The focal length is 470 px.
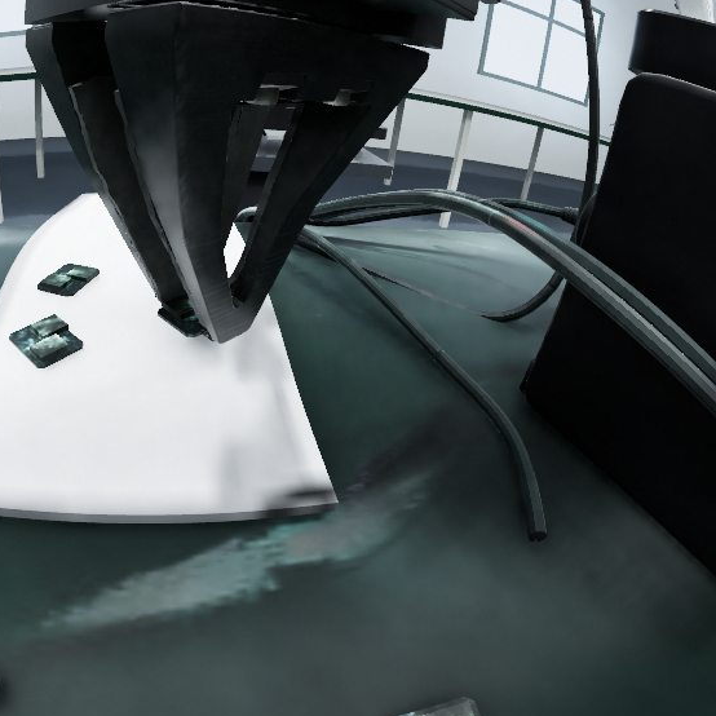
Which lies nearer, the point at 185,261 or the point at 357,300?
the point at 185,261

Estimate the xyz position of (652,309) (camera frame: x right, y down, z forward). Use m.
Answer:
(0.054, -0.007, 0.074)

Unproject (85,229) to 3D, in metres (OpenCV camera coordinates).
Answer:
(-0.116, -0.053, 0.171)

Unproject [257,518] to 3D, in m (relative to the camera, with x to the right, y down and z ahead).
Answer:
(-0.019, 0.032, 0.088)

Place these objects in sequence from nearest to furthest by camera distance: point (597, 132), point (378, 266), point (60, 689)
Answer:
point (60, 689), point (597, 132), point (378, 266)

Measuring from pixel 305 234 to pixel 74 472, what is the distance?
0.433 feet

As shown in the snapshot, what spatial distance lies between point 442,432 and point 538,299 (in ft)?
0.26

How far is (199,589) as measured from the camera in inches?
2.88

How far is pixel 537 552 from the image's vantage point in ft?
0.30

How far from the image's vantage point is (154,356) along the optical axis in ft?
0.38

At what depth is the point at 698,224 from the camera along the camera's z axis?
0.08m

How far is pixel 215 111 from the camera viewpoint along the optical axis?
0.06 m

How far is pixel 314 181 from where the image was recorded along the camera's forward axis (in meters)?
0.10

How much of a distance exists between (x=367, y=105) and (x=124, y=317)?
0.09m

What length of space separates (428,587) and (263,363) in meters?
0.07

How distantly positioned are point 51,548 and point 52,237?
0.14 m

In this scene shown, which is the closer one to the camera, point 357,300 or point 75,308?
point 75,308

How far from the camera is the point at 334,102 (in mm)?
82

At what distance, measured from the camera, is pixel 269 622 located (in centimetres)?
7.1

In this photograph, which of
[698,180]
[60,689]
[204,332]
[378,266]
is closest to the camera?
[60,689]

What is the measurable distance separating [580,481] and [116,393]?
0.12 metres

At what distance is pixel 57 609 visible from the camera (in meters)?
0.06

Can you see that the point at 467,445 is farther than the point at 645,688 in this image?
Yes
